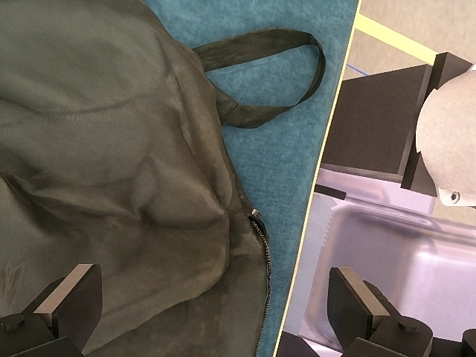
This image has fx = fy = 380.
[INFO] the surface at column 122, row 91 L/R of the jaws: Left.
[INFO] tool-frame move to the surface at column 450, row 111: 0.259 m right, 0.066 m up, 0.282 m forward.
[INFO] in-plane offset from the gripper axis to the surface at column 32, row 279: 0.134 m left, 0.052 m down.
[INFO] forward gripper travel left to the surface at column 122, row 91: 0.159 m.
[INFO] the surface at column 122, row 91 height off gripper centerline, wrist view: 0.081 m up.
